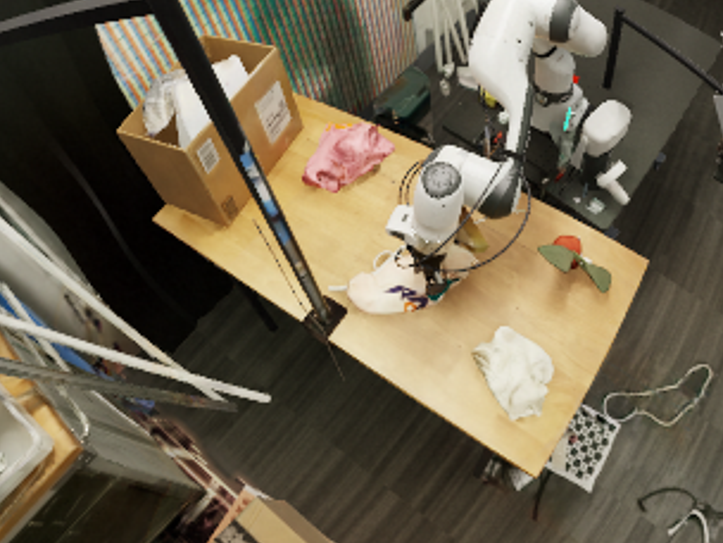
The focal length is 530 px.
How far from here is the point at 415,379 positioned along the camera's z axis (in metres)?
1.120

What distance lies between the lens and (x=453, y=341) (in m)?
1.151

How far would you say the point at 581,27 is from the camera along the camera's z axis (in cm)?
112.2

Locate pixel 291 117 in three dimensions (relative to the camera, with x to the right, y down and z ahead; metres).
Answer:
(-0.191, -0.435, 1.445)

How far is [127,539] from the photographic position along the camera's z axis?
58.93 inches

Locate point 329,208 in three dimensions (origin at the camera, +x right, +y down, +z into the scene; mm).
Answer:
(-82, -164, 1369)

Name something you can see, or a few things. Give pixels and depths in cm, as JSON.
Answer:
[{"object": "white cloth", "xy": [500, 363], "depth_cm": 107.4}, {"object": "crumpled pink cloth", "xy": [365, 144], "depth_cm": 135.7}, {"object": "red plush toy", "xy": [564, 260], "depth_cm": 108.8}]

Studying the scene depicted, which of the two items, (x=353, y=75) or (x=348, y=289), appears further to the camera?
(x=353, y=75)

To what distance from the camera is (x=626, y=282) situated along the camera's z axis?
3.806 feet

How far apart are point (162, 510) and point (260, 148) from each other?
1.231m

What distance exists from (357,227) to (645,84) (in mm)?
1194

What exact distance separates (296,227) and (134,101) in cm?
67.7

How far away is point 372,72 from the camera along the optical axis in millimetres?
2387

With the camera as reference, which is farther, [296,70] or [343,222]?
[296,70]

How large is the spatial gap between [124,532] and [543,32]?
181.3 centimetres

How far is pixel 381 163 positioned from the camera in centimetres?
142.0

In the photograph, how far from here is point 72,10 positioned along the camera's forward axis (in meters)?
0.509

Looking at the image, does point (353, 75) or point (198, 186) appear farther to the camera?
point (353, 75)
